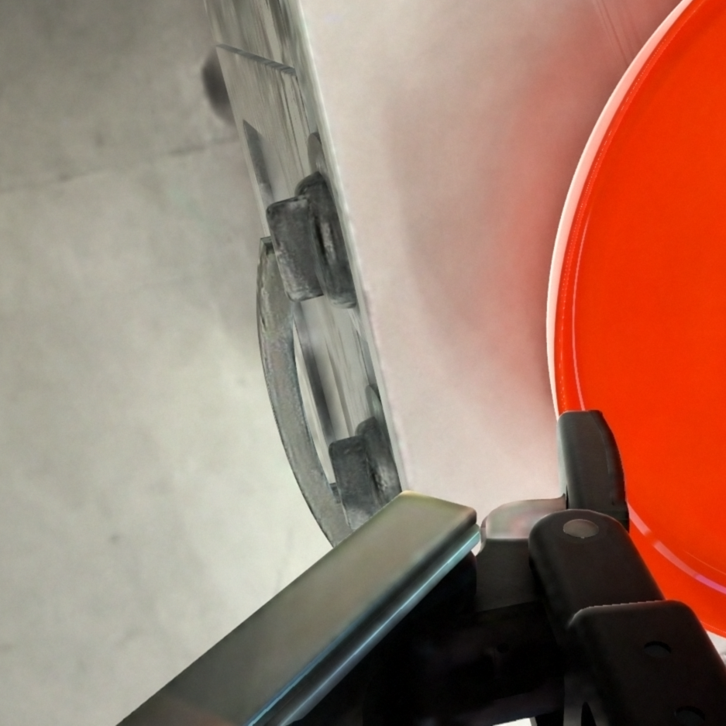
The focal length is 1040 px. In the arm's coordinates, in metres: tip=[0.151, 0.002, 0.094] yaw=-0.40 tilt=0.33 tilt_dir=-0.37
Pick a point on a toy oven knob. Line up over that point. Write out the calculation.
Toy oven knob: pixel (325, 273)
Spot straight below the gripper: (559, 360)
Gap right in the picture ~ -0.037 m
Gap up in the picture ~ 0.003 m
Picture right, in the arm's axes = (cos(yaw), sin(yaw)) = (cos(-0.40), sin(-0.40)) = (0.921, -0.389)
Picture up, in the arm's axes = (-sin(yaw), cos(yaw)) = (0.389, 0.921)
Move = gap right * picture right + gap up * picture up = -0.037 * (0.921, -0.389) + 0.003 * (0.389, 0.921) = (-0.033, 0.017) m
Target = tip + move = (0.151, 0.002) + (-0.033, 0.017) = (0.118, 0.019) m
Distance to move = sqrt((-0.033)**2 + 0.017**2) = 0.037 m
Already lined up (within 0.02 m)? 0.037 >= 0.02, so no
